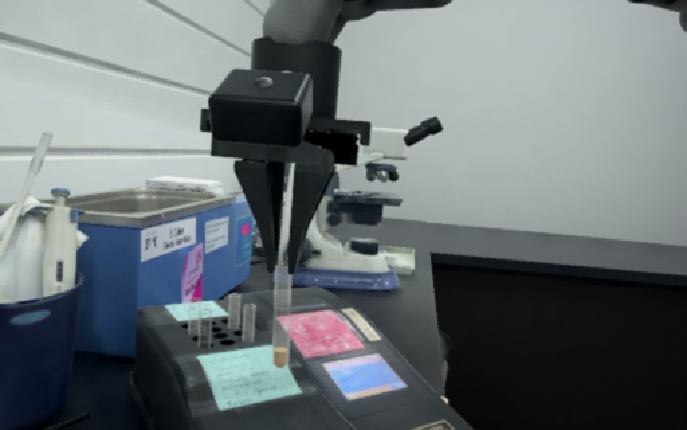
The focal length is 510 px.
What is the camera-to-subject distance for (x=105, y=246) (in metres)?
0.628

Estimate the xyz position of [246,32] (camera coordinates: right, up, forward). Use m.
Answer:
(-0.373, 0.697, 1.967)

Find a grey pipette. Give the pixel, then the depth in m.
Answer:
[61, 245], 0.539 m

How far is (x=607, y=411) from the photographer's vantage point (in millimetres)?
1555

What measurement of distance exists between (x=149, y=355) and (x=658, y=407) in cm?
159.6

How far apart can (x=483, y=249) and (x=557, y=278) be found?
9.27 inches

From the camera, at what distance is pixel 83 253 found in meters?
0.634

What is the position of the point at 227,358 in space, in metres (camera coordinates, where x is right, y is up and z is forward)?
(-0.102, -0.126, 0.451)

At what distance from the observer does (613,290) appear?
4.950 ft

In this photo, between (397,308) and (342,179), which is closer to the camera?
(397,308)

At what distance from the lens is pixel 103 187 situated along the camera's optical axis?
1182 mm

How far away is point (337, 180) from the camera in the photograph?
196.1 centimetres

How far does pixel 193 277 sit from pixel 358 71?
158.6 centimetres

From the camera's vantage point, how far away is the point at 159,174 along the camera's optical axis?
1.421m

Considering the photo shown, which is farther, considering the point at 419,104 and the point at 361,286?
the point at 419,104

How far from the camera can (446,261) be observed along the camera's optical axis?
152.7cm

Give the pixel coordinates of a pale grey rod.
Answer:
(20,202)

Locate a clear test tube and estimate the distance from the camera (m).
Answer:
[204,317], 0.467 m

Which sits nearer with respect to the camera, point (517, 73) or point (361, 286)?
point (361, 286)

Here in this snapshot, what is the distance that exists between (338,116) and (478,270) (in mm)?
993
